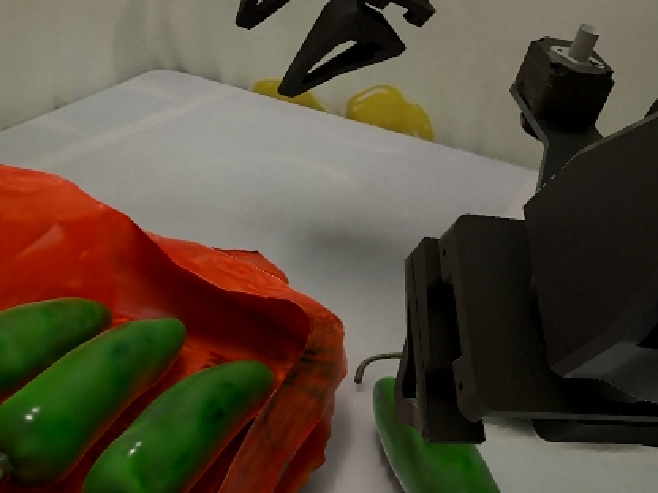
Input: Give me the depth of pixel (x=45, y=60).
Output: around 78.7 centimetres
Input: Calculate the distance from pixel (x=595, y=367) to the green pepper seen at (x=24, y=457).
Output: around 22.1 centimetres
Input: Does the camera see pixel (x=67, y=13) at a greater distance than the green pepper seen at (x=24, y=457)?
Output: yep
